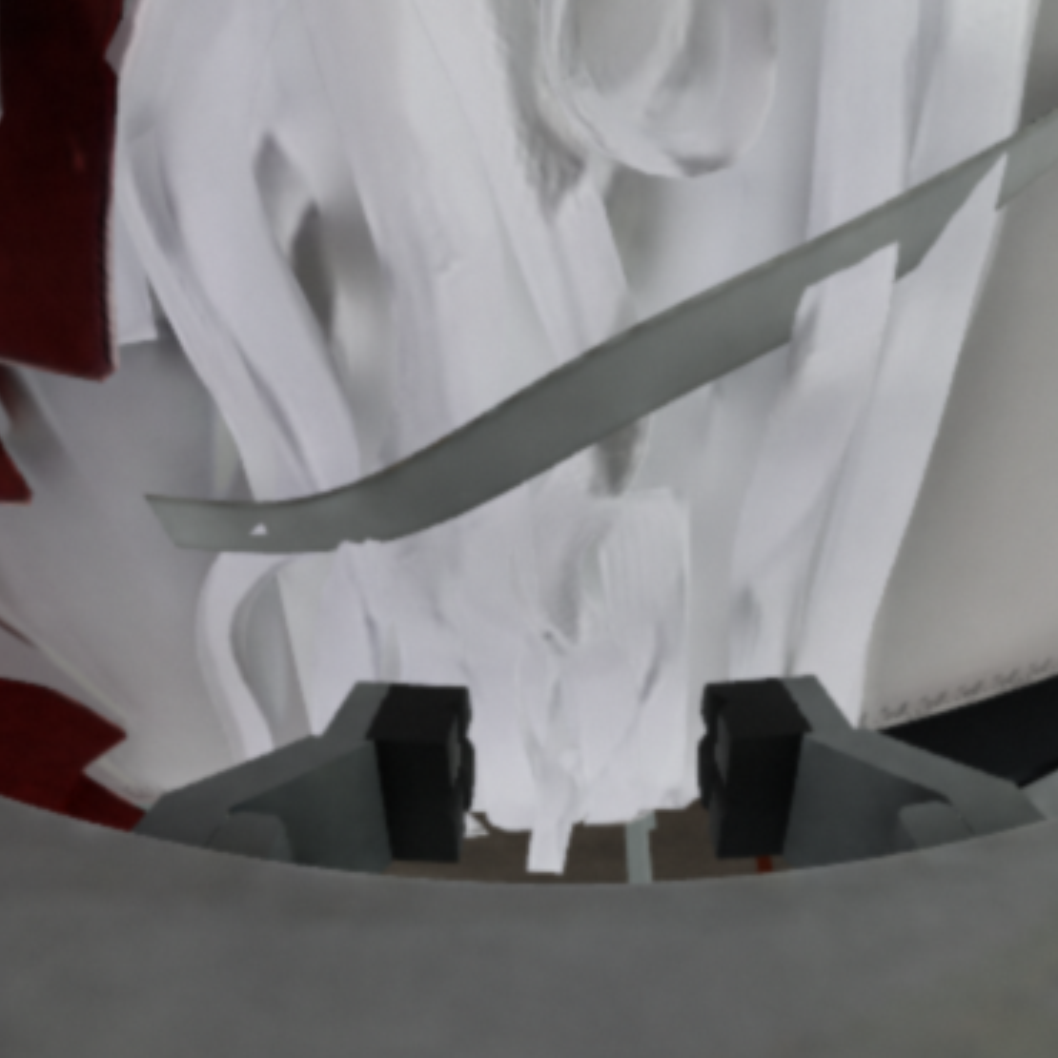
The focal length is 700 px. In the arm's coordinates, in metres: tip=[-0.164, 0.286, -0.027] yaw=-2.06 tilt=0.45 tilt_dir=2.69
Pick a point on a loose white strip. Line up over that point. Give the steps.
Loose white strip: pixel (559, 824)
Going straight down, the gripper lands at: (583, 657)
Gap right in the picture ≈ -0.005 m
Gap up in the picture ≈ -0.059 m
Picture right, in the arm's axes = (cos(yaw), sin(yaw)) = (cos(-2.06), sin(-2.06)) = (-0.470, -0.883)
Picture up, in the arm's axes = (-sin(yaw), cos(yaw)) = (0.883, -0.470)
Move = gap right * picture right + gap up * picture up = -0.005 * (-0.470, -0.883) + (-0.059) * (0.883, -0.470) = (-0.050, 0.032) m
New position = tip + move = (-0.164, 0.286) + (-0.050, 0.032) = (-0.214, 0.318) m
Length of the move = sqrt((-0.050)^2 + 0.032^2) = 0.059 m
Lined up before moving (within 0.02 m)? 0.059 >= 0.02, so no
